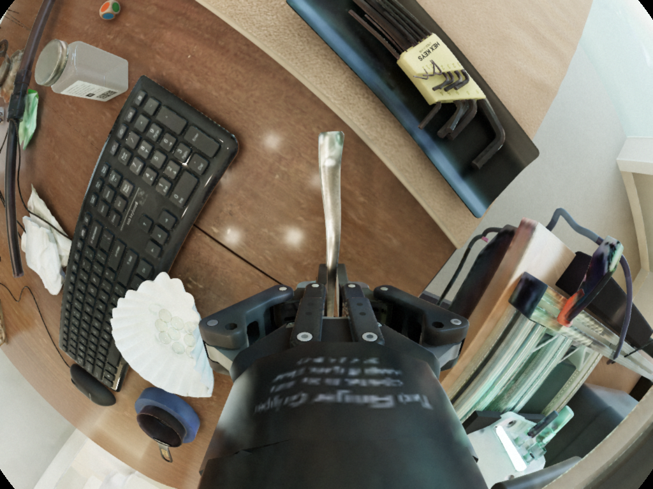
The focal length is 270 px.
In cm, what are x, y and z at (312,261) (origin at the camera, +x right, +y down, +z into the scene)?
(-1.4, 1.7, 26.8)

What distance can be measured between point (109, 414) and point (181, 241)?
471 mm

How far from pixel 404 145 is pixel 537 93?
0.189 m

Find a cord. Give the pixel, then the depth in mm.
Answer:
(627, 315), 183 mm

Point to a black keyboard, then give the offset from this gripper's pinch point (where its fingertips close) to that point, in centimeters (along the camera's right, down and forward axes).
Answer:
(166, 196), offset (-16.0, -7.1, 2.7)

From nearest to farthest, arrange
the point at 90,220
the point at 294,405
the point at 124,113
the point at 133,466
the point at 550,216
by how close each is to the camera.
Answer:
the point at 294,405 → the point at 124,113 → the point at 90,220 → the point at 133,466 → the point at 550,216

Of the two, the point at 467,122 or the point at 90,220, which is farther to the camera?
the point at 90,220

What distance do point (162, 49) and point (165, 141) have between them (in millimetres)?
116

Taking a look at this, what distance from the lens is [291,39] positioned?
20.3cm

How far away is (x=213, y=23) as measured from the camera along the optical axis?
0.653 ft

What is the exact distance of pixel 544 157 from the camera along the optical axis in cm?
95.1

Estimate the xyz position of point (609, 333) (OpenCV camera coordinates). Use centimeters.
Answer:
(40.9, 12.9, 22.7)

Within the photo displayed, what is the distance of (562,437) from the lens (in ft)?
0.792

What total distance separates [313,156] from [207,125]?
10.2cm

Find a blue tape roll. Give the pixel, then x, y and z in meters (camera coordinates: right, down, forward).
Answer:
(187, 417), at (-0.204, 0.255, 0.310)

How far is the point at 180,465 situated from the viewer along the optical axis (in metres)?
0.391

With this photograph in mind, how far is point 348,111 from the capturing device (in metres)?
0.224

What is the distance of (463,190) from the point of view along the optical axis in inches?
8.63

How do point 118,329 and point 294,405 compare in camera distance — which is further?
point 118,329

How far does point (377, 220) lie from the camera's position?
258mm

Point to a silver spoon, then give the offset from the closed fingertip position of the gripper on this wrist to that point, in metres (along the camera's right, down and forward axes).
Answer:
(331, 207), offset (0.000, -0.050, -0.018)

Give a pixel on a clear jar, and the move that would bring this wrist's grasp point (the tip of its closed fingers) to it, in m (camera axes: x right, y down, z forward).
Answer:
[79, 76], offset (-0.223, -0.174, -0.068)

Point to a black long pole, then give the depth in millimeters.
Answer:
(18, 272), 209 millimeters
